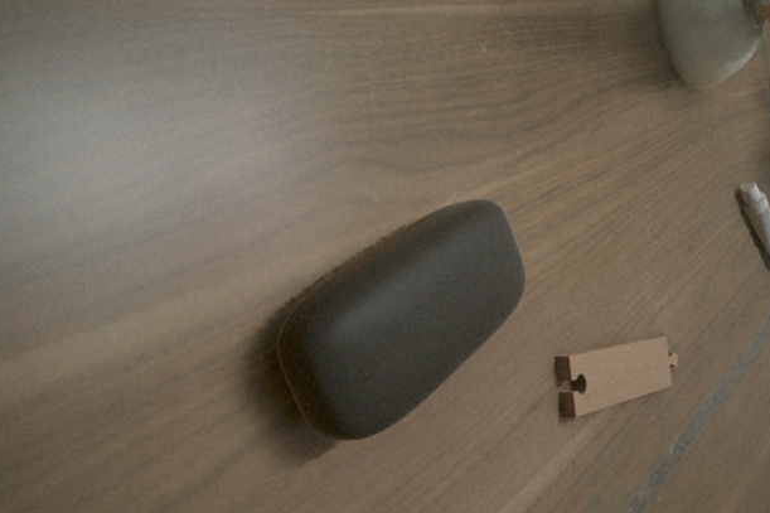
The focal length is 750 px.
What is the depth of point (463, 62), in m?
0.444
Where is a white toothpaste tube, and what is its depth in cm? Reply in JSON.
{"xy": [768, 227], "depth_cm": 79.3}
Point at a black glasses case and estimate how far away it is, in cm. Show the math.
Position in the image: (412, 323)
Edge pixels: (364, 254), (447, 379)
Size in the image = √((447 − 364)² + (379 − 254)²) = 150 px
Actual size ≈ 6.7 cm
Depth = focal length × actual size ÷ size in the image = 750 × 6.7 ÷ 150 = 33.5 cm
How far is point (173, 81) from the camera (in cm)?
29.6
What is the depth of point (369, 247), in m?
0.368
